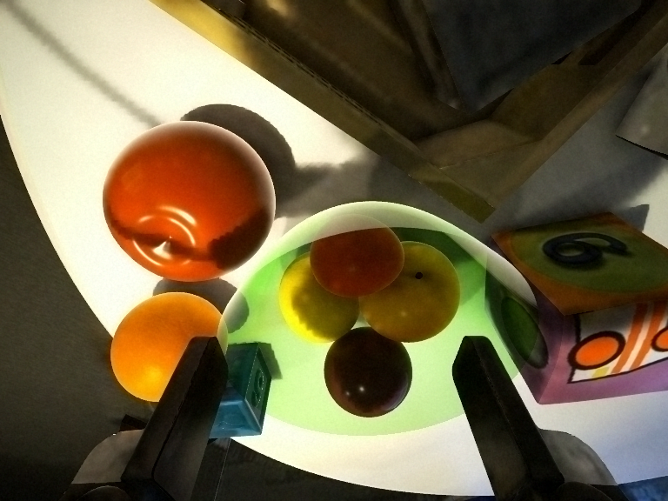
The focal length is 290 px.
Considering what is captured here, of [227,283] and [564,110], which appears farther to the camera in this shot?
[227,283]

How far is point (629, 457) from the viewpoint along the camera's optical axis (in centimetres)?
40.3

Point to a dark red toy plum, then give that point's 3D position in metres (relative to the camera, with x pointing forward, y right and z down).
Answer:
(366, 371), at (0.157, 0.018, 0.066)

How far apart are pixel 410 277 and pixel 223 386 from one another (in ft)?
0.342

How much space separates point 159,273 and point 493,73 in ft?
0.499

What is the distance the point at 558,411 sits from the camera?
0.333 meters

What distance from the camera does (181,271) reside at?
0.412 ft

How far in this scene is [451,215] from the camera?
0.627 feet

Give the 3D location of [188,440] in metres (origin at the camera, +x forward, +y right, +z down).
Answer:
(0.072, -0.037, 0.048)

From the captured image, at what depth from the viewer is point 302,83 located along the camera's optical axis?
102 millimetres

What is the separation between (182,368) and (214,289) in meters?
0.156

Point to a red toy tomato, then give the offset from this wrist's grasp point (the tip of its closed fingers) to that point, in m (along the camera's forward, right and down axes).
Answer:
[186, 208], offset (0.007, -0.058, -0.044)

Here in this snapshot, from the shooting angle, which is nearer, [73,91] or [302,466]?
[73,91]

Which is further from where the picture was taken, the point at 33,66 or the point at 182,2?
the point at 33,66

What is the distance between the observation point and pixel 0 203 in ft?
4.333

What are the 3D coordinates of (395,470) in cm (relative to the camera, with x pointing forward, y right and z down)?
(42.4, 9.1, 32.6)

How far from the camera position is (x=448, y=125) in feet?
0.508

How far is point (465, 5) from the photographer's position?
0.288 ft

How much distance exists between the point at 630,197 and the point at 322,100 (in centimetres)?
21.2
